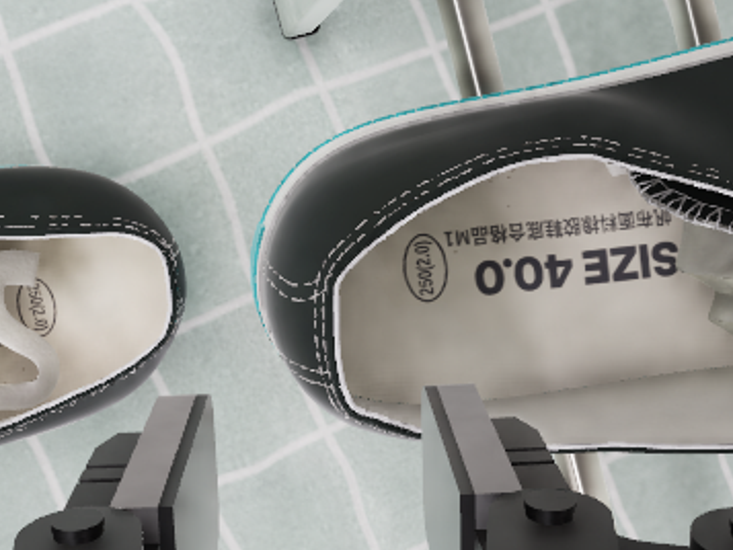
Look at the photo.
1. How far does the surface at <481, 356> lie from the point of view of this shot, in cm?
Around 27.4 cm.
2. Report the depth value at the surface at <604, 265>. In cm, please.
Depth: 27.6 cm.
3. Now find how far the surface at <705, 415> is from the surface at <604, 265>. In cm, please.
Looks like 4.5 cm.
4. I need to know which is nearer the camera, the surface at <341, 200> or the surface at <530, 356>.
The surface at <341, 200> is the nearer one.
5. is the surface at <419, 319> nearer to camera compared to the surface at <272, 368>
(Y/N)
Y
6. Compute the depth of the surface at <705, 415> in camera coordinates. In cm, please.
Roughly 24.7 cm.
7. Find the distance between the surface at <419, 319> and the surface at <481, 356>. In cm, please.
Around 1.7 cm.
